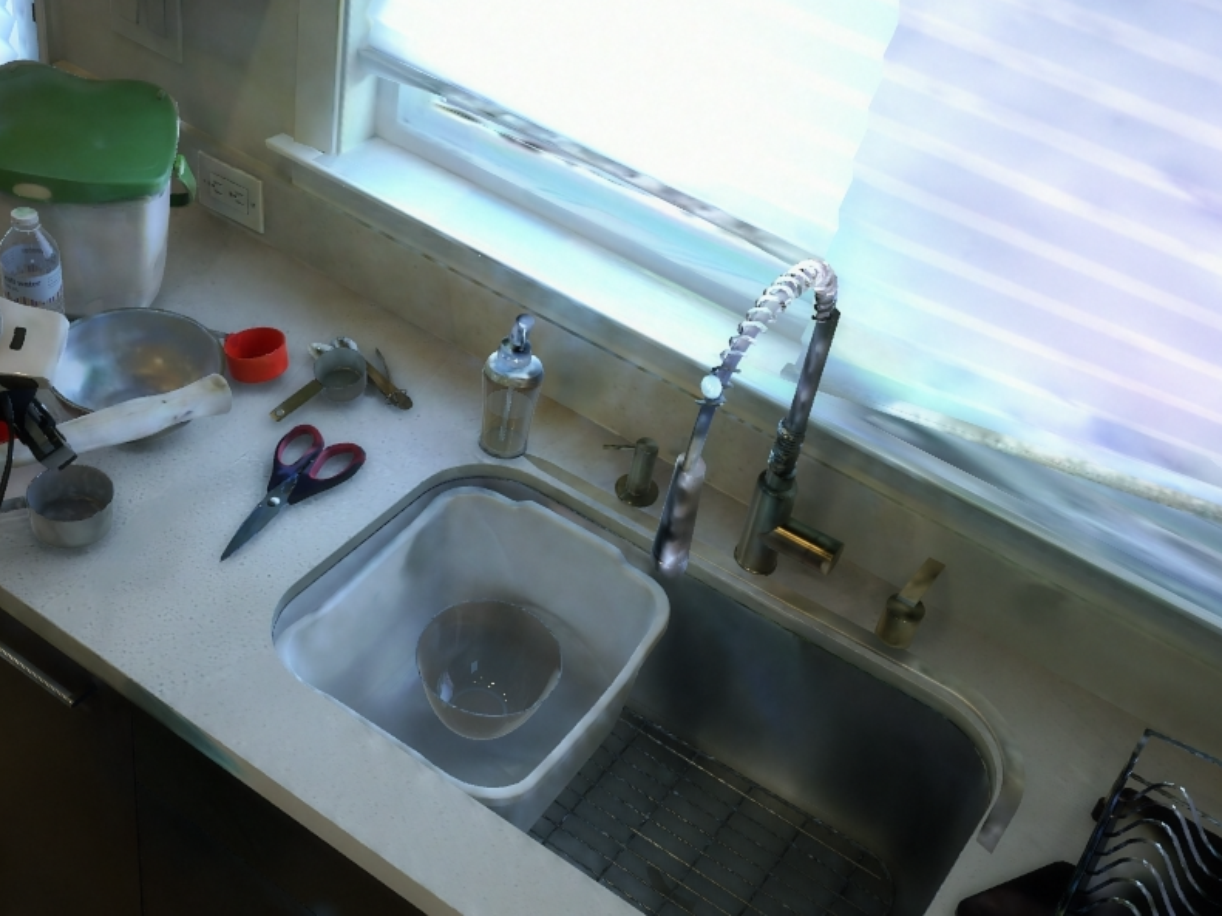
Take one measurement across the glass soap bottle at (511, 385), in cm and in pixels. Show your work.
Real size ~ 6.6 cm
Edges: (482, 384), (541, 387)
Size in the image = sqrt((541 - 482)**2 + (387 - 384)**2) = 59 px
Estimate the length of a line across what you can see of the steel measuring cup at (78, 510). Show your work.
Real size ~ 9.4 cm
Edges: (32, 480), (109, 531)
Size in the image = sqrt((109 - 32)**2 + (531 - 480)**2) = 92 px
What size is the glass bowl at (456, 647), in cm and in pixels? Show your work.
Real size ~ 16.3 cm
Edges: (426, 695), (552, 632)
Size in the image = sqrt((552 - 426)**2 + (695 - 632)**2) = 141 px
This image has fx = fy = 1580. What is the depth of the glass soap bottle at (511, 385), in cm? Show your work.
Depth = focal length * real size / size in the image = 1580 * 6.6 / 59 = 176.7 cm
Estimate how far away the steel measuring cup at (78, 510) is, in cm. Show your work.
Depth = focal length * real size / size in the image = 1580 * 9.4 / 92 = 161.4 cm
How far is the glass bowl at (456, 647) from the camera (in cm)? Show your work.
Depth = focal length * real size / size in the image = 1580 * 16.3 / 141 = 182.7 cm
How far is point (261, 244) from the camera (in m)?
2.06
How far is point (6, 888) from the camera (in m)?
2.00
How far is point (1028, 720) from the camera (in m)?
1.60
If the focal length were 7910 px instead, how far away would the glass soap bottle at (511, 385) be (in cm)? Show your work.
Depth = focal length * real size / size in the image = 7910 * 6.6 / 59 = 884.8 cm
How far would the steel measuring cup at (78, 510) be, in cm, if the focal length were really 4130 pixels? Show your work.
Depth = focal length * real size / size in the image = 4130 * 9.4 / 92 = 422.0 cm
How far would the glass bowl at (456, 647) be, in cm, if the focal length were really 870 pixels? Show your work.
Depth = focal length * real size / size in the image = 870 * 16.3 / 141 = 100.6 cm
